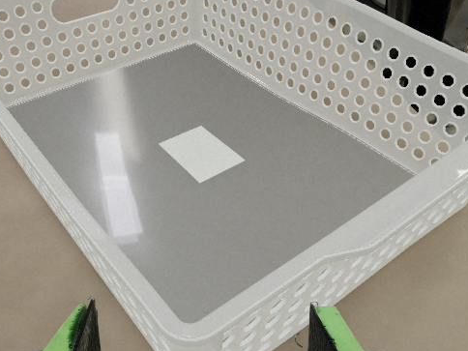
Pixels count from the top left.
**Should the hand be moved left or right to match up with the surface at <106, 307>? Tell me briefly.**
Hmm, left.

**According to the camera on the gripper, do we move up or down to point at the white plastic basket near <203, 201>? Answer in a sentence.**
Move the hand up.

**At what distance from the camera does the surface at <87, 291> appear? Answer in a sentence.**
It's about 232 mm away.

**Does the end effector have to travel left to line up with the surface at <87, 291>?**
yep

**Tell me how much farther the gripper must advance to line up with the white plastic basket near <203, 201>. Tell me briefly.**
Around 120 mm to go.

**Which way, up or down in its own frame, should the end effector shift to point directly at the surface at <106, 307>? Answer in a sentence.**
Shift down.

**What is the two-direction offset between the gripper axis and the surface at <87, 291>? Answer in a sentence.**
It's 61 mm left and 14 mm down.

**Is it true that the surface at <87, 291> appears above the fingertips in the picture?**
Yep.

